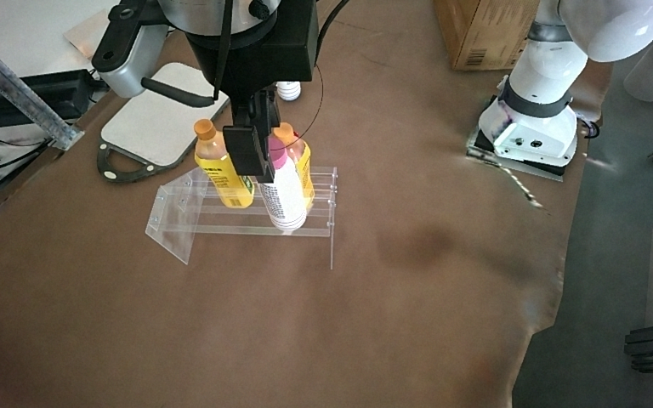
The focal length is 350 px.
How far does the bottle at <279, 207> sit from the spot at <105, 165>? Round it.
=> 0.59 meters
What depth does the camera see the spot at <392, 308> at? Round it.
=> 0.68 meters
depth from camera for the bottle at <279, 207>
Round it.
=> 0.50 meters
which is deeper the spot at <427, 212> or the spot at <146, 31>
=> the spot at <427, 212>
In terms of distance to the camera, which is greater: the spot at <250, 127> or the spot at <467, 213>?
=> the spot at <467, 213>
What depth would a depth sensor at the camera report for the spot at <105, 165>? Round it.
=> 0.84 meters
